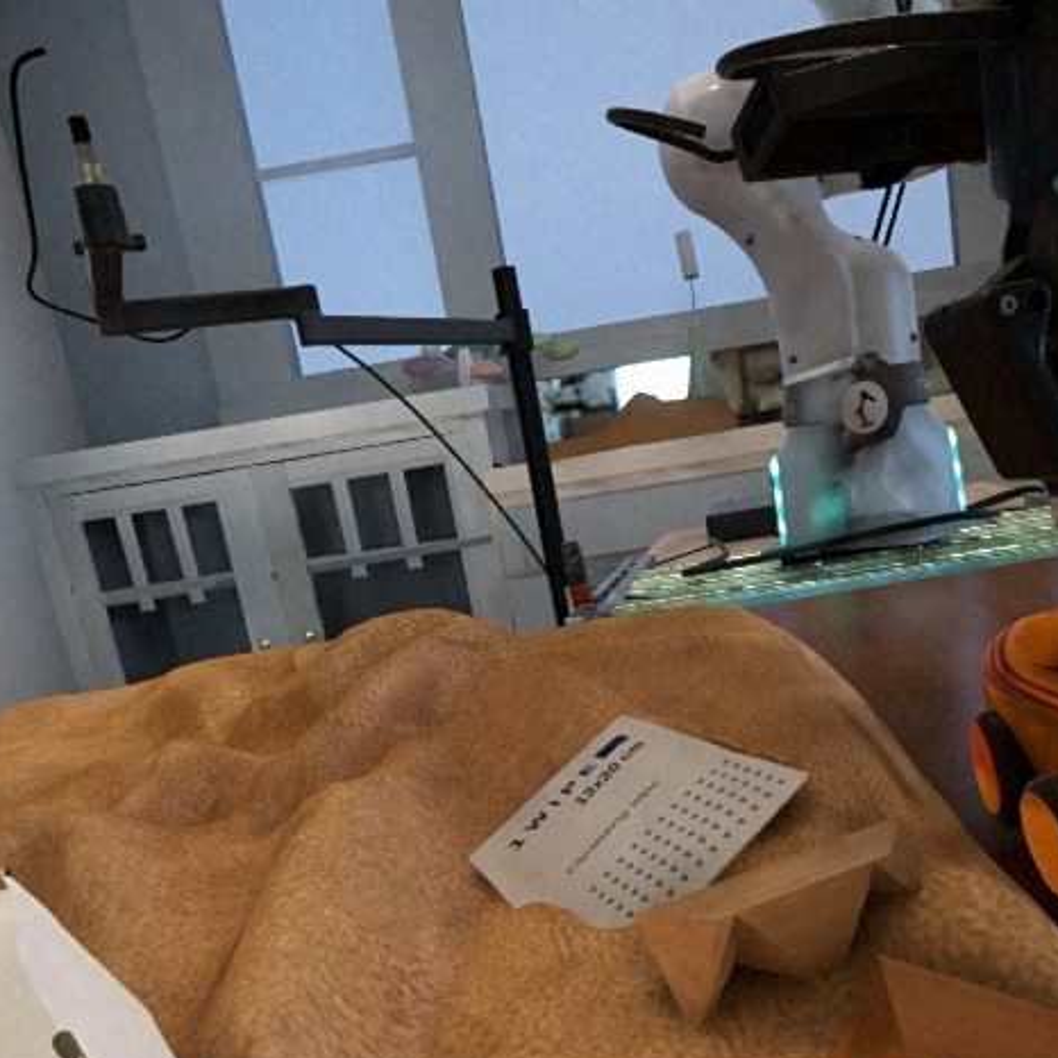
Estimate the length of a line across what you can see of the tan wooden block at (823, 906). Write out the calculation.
Physical size ~ 5.4 cm
Endpoints: (663, 974), (916, 868)
Apparent size = sqrt((916 - 663)**2 + (974 - 868)**2) = 274 px
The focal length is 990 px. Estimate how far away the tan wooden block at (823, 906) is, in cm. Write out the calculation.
Depth = focal length * physical size / apparent size = 990 * 5.4 / 274 = 19.5 cm
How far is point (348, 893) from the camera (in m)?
0.228
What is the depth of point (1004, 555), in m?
0.752
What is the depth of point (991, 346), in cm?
26.8
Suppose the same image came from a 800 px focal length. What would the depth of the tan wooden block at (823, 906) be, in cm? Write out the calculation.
Depth = focal length * physical size / apparent size = 800 * 5.4 / 274 = 15.8 cm
